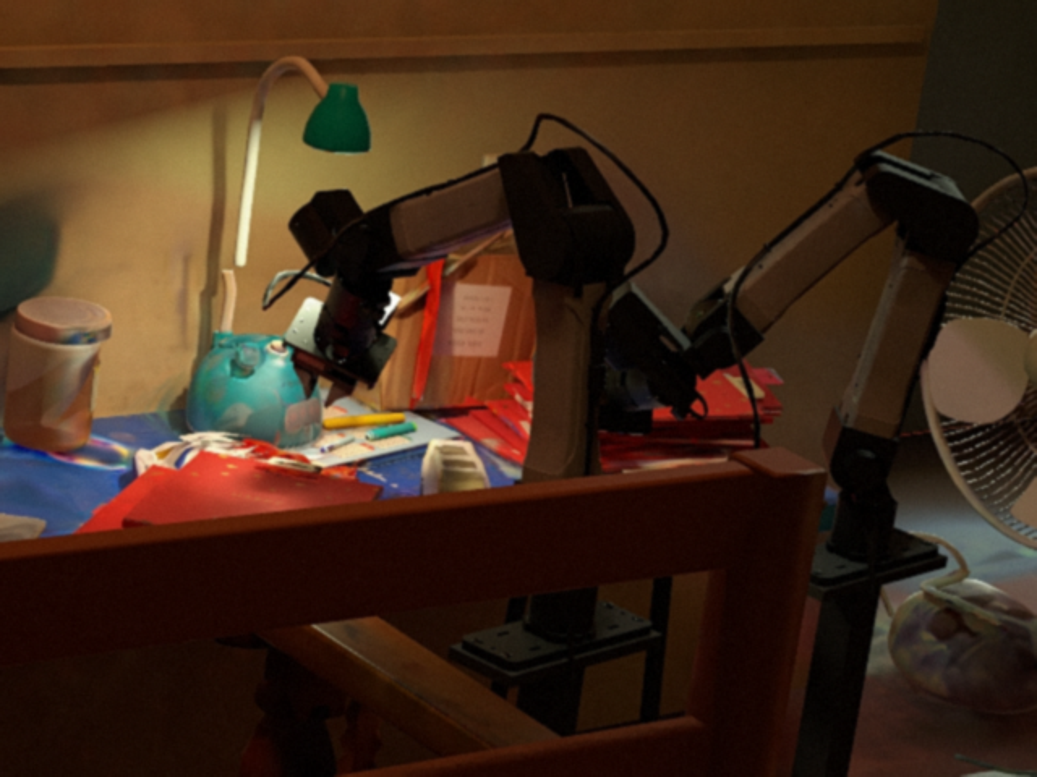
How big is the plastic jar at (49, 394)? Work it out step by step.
Actual size ≈ 11.7 cm
Edges: (44, 451), (55, 344)
Size in the image = √((55 − 44)² + (451 − 344)²) = 108 px
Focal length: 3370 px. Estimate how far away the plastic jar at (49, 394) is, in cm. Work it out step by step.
Distance = focal length × actual size / size in the image = 3370 × 11.7 / 108 = 365.1 cm
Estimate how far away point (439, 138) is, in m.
3.81
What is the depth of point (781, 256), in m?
3.36
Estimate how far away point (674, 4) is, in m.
3.97
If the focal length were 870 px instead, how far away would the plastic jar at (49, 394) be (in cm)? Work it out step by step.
Distance = focal length × actual size / size in the image = 870 × 11.7 / 108 = 94.2 cm
